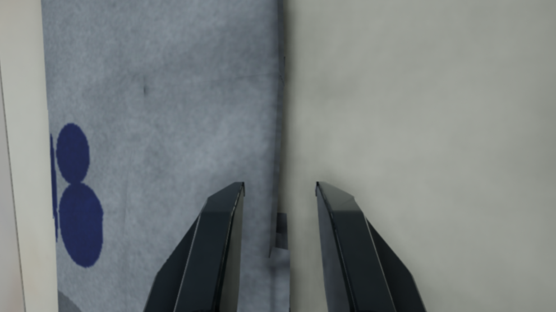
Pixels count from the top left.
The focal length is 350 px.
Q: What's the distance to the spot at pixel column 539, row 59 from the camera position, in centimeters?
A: 9.6 cm.
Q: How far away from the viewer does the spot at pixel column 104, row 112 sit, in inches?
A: 6.7 in.
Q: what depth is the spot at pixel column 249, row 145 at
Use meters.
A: 0.129 m.
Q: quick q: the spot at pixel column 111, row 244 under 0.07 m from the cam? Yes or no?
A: No.
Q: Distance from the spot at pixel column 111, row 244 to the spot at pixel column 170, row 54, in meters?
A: 0.097 m.
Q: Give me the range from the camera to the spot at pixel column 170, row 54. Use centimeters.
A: 14.9 cm.
